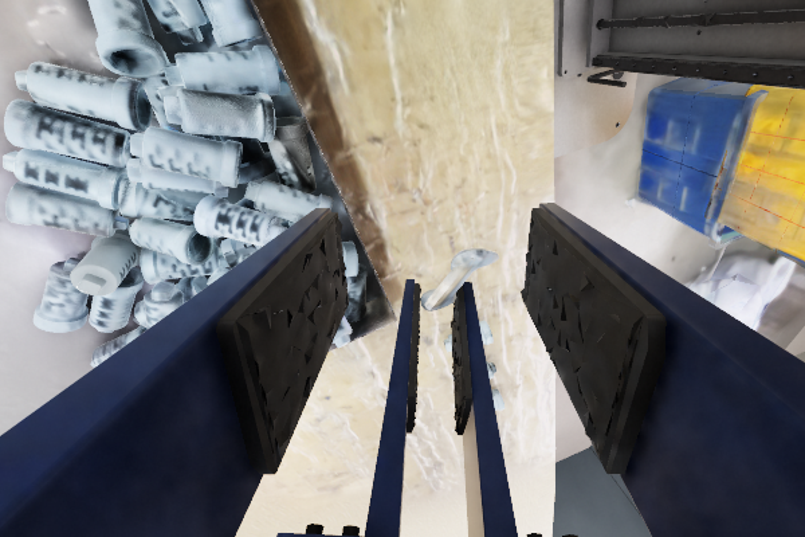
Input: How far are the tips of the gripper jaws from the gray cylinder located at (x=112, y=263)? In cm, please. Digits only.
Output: 13.5
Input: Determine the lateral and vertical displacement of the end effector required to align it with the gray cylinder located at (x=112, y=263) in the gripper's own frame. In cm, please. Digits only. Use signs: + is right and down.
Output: (-12.6, 2.1)
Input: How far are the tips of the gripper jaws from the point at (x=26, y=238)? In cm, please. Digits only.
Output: 17.8
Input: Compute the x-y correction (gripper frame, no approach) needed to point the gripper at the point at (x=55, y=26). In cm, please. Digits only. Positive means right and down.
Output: (-12.7, -6.0)
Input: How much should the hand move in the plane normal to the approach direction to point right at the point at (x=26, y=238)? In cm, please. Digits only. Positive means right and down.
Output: (-16.9, 1.4)
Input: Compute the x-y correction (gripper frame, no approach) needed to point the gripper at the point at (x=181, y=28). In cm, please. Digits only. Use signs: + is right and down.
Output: (-8.5, -5.9)
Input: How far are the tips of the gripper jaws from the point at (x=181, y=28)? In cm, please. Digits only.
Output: 11.8
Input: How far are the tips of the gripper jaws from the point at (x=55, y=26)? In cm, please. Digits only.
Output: 15.2
